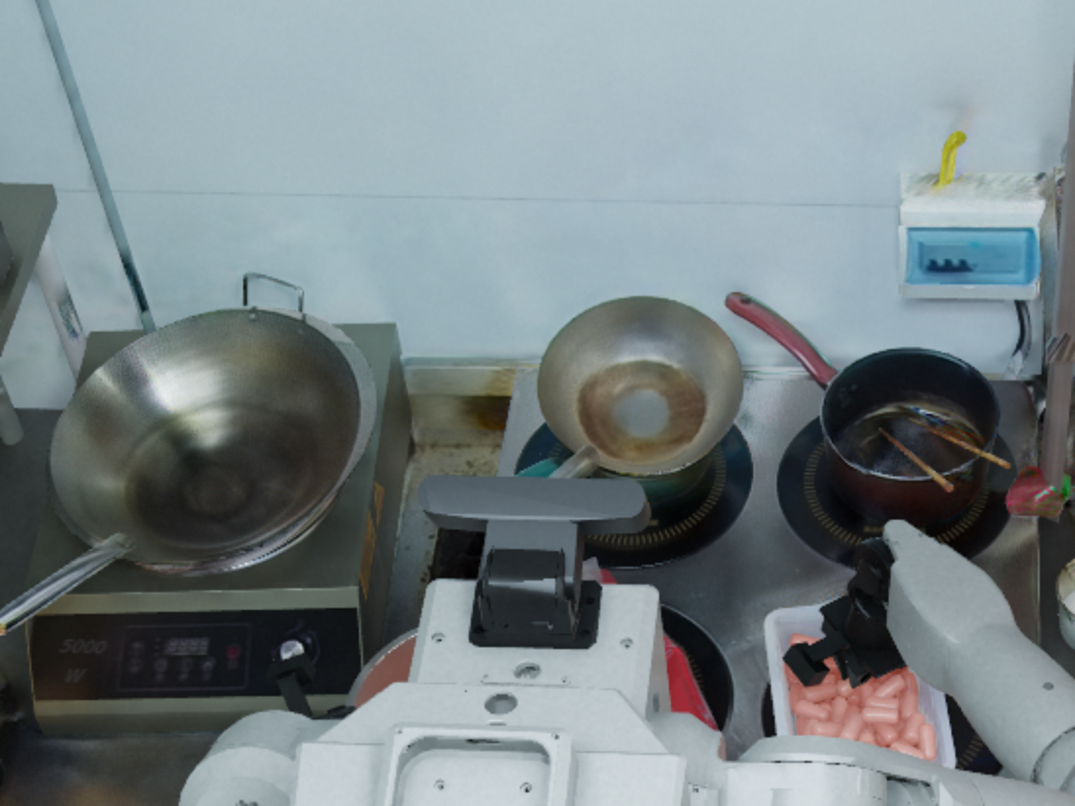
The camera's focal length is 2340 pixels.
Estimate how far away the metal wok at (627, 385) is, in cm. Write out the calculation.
Real size ≈ 24.4 cm
Endpoints: (537, 391), (743, 378)
Apparent size = √((743 − 537)² + (391 − 378)²) = 206 px
Distance = focal length × real size ÷ apparent size = 2340 × 24.4 ÷ 206 = 277.2 cm
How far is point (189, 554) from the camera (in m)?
2.768
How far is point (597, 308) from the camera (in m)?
2.828
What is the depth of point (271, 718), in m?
1.872
